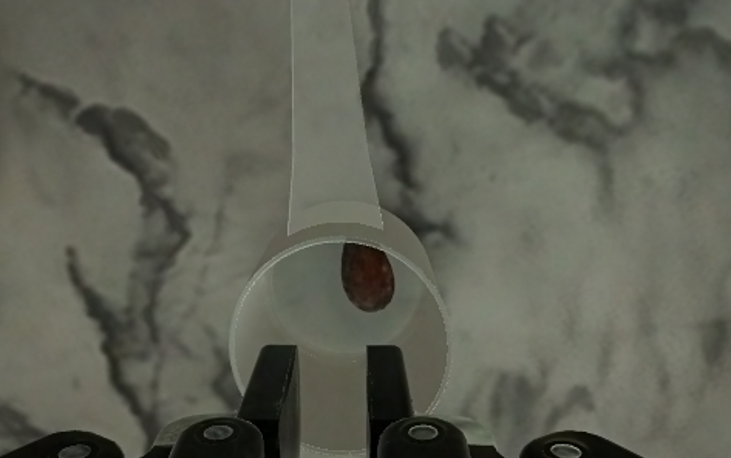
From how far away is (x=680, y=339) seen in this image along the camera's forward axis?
0.22 m

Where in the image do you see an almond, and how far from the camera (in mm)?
(357, 276), 202 mm

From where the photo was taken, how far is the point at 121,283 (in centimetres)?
21.3

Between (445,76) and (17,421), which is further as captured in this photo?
(17,421)

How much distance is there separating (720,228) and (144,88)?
0.489 feet

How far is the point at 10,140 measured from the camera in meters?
0.20

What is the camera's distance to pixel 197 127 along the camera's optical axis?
204 mm

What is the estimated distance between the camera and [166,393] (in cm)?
22.0

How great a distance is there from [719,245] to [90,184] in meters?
0.16

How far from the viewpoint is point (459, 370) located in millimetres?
219

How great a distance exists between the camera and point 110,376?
219 millimetres

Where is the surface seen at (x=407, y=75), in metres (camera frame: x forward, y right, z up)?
(0.202, 0.010, 0.038)

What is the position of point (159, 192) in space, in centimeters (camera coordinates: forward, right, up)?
(20.8, -5.2, 0.9)

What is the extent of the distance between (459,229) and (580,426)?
0.06 metres

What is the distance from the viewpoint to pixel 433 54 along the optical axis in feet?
0.66

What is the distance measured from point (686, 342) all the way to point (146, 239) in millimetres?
143
